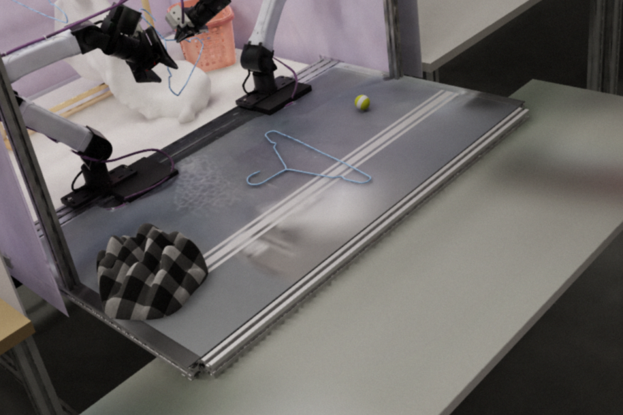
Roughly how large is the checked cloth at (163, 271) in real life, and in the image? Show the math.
Actual size ≈ 22.6 cm
Opposite edges: (96, 271), (208, 271)
Size in the image = 208 - 96 = 112 px
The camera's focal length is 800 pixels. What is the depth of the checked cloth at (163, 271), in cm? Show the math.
Distance = focal length · actual size / size in the image = 800 · 22.6 / 112 = 161.4 cm
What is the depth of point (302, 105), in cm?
229.8
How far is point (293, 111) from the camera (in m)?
2.273
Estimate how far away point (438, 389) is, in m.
1.342
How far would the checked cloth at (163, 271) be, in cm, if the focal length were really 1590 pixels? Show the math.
Distance = focal length · actual size / size in the image = 1590 · 22.6 / 112 = 320.8 cm
